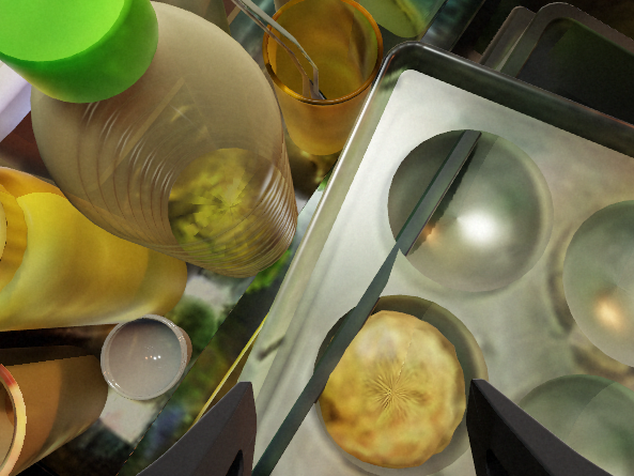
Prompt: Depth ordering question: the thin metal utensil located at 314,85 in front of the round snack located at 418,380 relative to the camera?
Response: no

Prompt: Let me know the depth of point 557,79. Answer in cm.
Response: 22.1 centimeters

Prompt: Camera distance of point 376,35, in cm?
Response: 23.7 centimeters

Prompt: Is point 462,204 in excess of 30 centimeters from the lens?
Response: no

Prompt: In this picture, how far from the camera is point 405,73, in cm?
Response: 18.4 centimeters

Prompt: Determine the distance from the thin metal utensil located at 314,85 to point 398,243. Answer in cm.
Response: 14.5 centimeters

